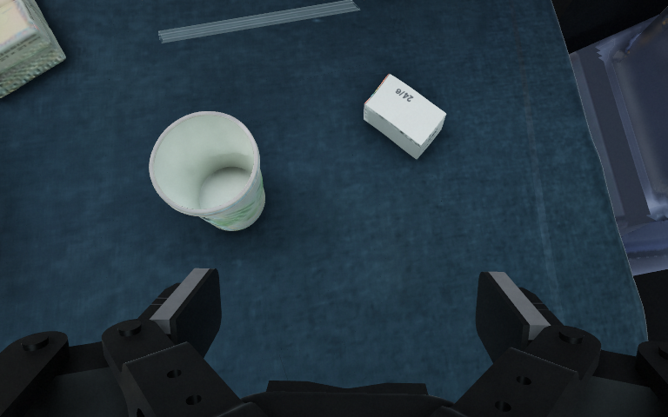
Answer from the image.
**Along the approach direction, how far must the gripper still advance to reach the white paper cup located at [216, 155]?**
203mm

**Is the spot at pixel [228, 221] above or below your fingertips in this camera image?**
above

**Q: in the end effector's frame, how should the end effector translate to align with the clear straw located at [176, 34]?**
156mm left; 117mm up

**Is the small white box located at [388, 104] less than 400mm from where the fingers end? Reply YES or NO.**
YES

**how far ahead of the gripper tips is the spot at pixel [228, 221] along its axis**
166mm

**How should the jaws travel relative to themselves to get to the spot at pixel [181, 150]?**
119mm left; 26mm up; 174mm forward

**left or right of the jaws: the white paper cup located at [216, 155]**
left

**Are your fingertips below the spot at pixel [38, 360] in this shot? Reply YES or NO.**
NO

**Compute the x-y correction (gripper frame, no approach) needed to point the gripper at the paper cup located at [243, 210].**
74mm left; 15mm down

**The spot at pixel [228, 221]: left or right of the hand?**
left

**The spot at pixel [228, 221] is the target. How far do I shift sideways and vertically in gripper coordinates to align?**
86mm left; 25mm down

